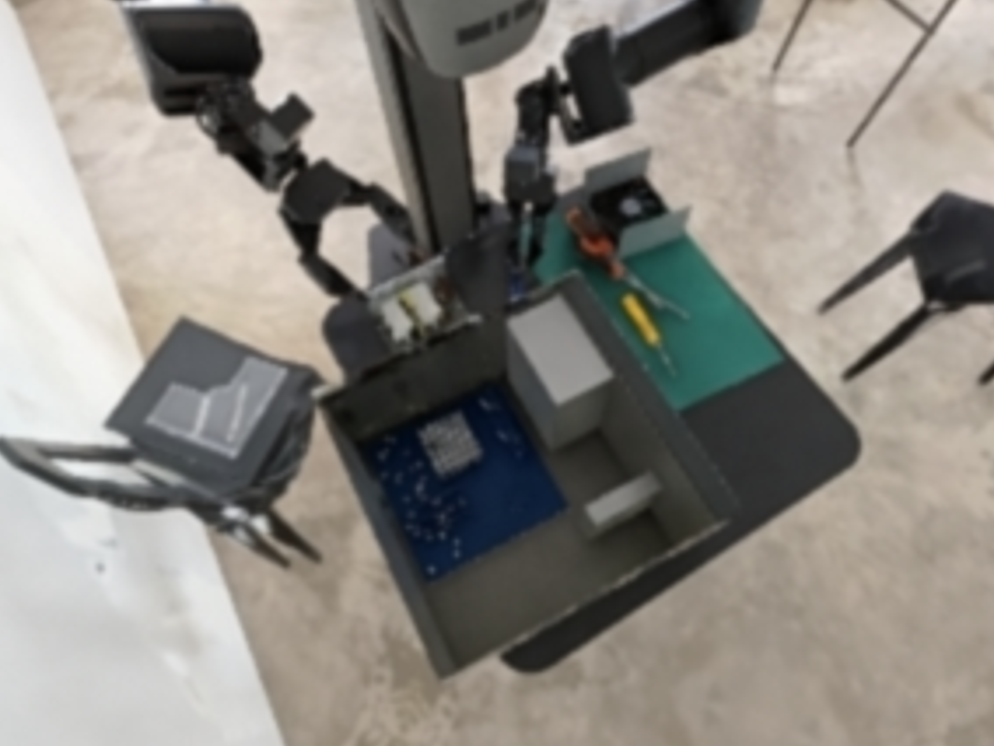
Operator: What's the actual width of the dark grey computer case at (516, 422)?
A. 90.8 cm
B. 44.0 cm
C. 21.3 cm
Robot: B.
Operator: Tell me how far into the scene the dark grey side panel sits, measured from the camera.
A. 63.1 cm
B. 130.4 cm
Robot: B.
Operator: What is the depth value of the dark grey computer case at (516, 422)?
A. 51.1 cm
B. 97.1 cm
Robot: B.
